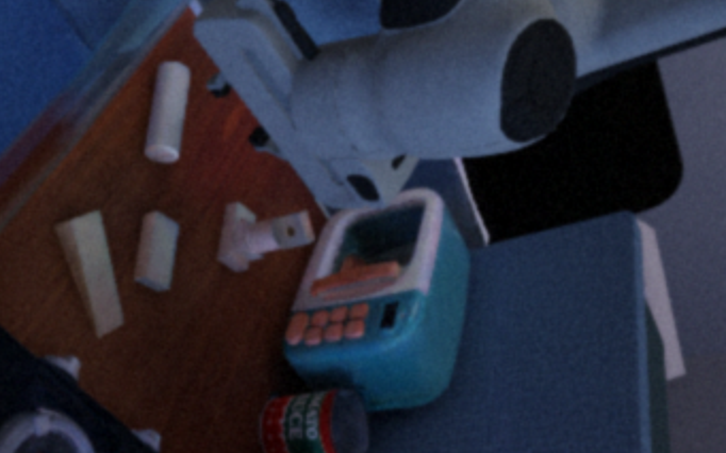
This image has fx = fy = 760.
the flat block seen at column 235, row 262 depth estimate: 0.707m
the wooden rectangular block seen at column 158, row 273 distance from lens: 0.609m
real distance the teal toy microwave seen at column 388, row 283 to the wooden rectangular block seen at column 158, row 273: 0.237m
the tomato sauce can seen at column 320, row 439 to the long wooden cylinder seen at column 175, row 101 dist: 0.325m
